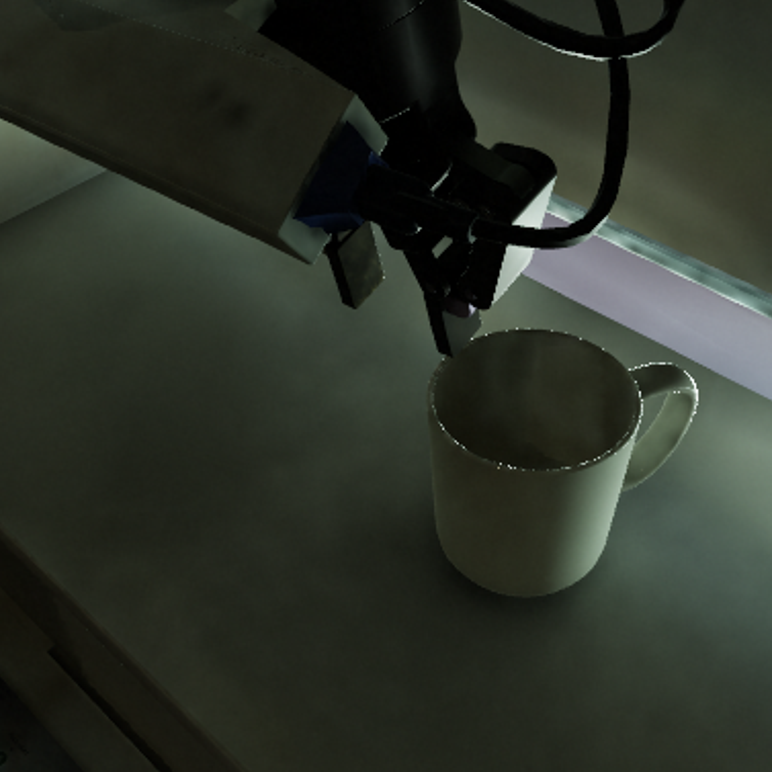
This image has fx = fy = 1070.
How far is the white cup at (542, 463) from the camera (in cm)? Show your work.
Physical span ≈ 12.1 cm
Endpoints: (505, 593), (578, 338)
Span in the image = √((578 - 505)² + (593 - 338)²) = 265 px
Distance from the camera = focal length · physical span / span in the image = 1070 · 12.1 / 265 = 48.9 cm
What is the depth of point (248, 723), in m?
0.468
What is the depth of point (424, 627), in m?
0.497
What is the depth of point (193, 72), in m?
0.262
